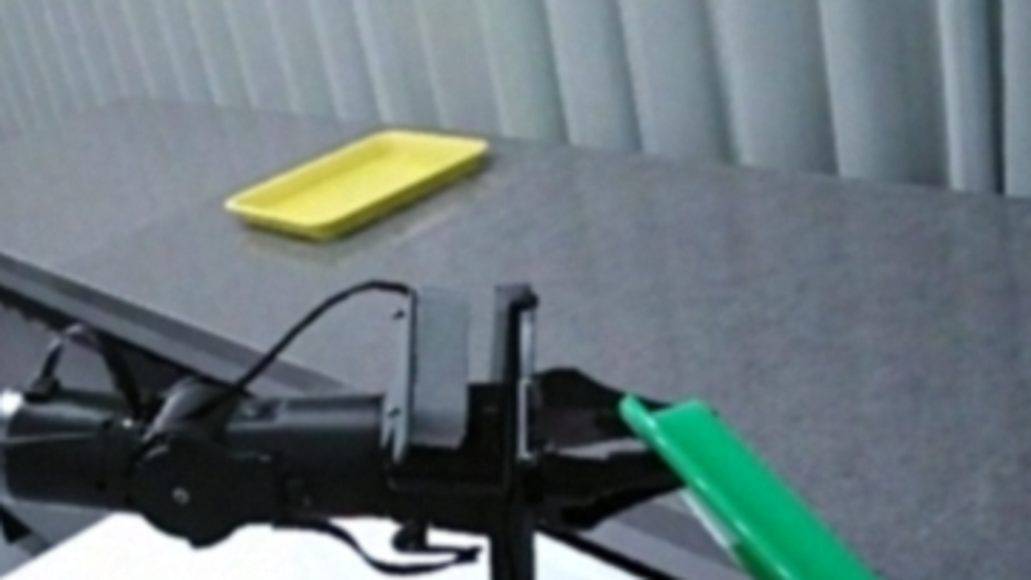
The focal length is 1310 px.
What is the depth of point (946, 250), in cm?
125.1
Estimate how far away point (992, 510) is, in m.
0.877
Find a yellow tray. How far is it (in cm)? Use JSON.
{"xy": [389, 178], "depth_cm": 188.2}
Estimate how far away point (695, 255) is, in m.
1.379
